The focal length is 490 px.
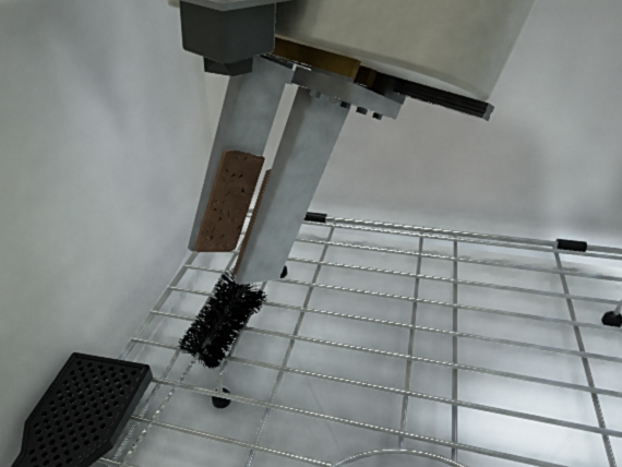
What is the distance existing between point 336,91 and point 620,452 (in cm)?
26.2

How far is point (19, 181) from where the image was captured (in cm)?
23.6

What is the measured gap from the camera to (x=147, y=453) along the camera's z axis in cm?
27.1

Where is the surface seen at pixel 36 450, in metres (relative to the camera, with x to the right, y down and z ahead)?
(-0.141, 0.112, 0.239)

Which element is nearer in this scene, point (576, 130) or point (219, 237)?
point (219, 237)

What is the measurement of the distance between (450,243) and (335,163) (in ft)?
0.41

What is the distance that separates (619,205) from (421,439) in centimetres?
27.6

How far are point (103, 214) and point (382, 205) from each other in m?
0.25

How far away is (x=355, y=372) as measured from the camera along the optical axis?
328 millimetres

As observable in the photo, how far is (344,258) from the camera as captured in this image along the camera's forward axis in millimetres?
432

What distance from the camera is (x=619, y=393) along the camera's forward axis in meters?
0.28

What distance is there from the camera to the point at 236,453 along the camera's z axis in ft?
0.90

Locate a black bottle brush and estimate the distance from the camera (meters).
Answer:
(232,304), 0.312 meters

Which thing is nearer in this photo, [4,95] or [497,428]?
[4,95]

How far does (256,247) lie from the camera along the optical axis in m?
0.20

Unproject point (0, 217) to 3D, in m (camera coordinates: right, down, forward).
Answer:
(-0.150, -0.008, 0.227)

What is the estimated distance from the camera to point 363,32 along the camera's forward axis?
15.9 cm

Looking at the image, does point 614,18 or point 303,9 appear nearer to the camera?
point 303,9
